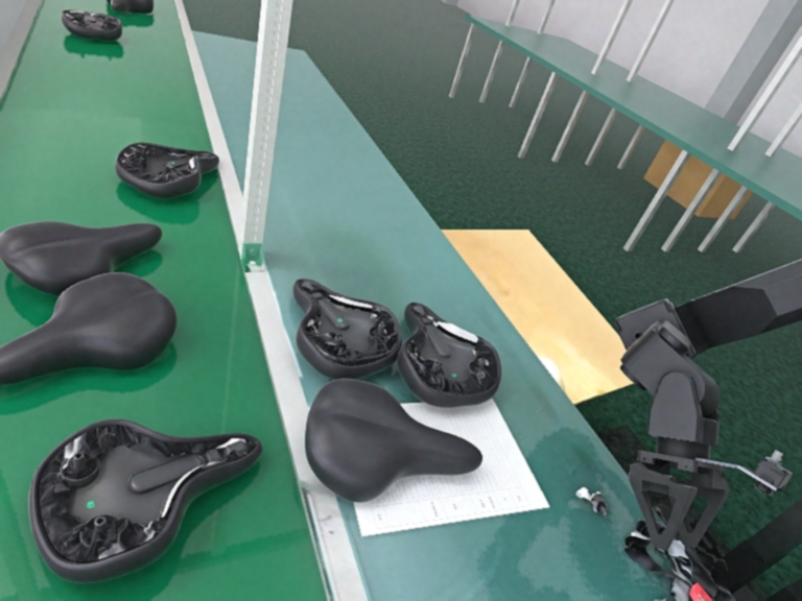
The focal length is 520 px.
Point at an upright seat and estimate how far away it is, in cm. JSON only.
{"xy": [377, 450], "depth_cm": 71.5}
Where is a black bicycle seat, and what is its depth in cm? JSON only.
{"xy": [133, 482], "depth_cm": 62.4}
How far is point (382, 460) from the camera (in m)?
0.71
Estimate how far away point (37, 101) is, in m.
1.41
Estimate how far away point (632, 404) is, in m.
2.27
